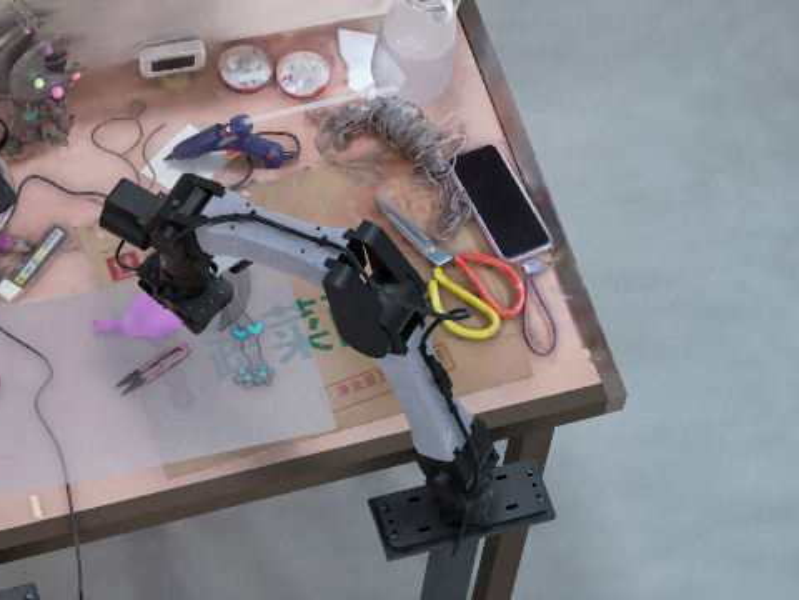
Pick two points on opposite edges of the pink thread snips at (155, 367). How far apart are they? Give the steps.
Real span ≈ 9.3 cm
Edge pixels: (126, 387), (188, 346)
Span in the image = √((188 − 126)² + (387 − 346)²) = 74 px
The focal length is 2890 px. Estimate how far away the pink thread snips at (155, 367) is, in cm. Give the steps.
Depth = focal length × real span ÷ span in the image = 2890 × 9.3 ÷ 74 = 363.2 cm
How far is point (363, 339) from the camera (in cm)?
315.0
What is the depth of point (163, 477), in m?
3.46
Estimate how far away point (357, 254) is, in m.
3.15
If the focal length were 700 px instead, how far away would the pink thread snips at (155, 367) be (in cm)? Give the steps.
Depth = focal length × real span ÷ span in the image = 700 × 9.3 ÷ 74 = 88.0 cm
